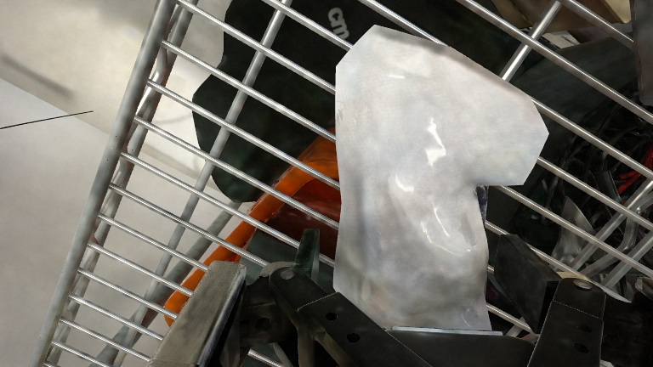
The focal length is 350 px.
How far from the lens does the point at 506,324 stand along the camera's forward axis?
291mm

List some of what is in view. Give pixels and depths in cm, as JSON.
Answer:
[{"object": "white plastic bag", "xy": [405, 91], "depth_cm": 13.2}]

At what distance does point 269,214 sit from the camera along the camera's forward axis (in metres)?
0.328

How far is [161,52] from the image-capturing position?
0.174 metres

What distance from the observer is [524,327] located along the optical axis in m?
0.199

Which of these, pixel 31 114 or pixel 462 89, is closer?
pixel 462 89

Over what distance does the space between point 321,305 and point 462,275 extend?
2.40 inches

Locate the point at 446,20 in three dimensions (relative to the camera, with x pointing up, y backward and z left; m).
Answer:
(0.201, -0.436, -0.148)

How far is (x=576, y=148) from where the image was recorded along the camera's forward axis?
332 millimetres

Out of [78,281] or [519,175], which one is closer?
[519,175]

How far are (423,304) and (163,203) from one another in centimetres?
74.7

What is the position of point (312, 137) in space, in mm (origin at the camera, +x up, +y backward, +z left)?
(67, -509, 20)

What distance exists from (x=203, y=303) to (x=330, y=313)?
3.3 centimetres

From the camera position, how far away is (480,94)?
0.377ft

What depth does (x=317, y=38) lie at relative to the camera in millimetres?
447

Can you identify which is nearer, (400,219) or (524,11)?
(400,219)

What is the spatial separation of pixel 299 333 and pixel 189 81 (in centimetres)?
87.2

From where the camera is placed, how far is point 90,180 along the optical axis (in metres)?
0.713
